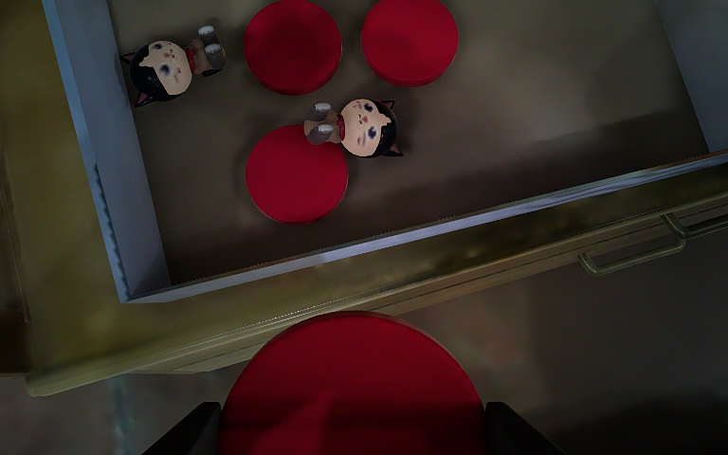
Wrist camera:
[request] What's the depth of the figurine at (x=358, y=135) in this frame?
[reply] 28.1 centimetres
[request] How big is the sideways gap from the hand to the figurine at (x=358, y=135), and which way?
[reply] Right 0.3 centimetres
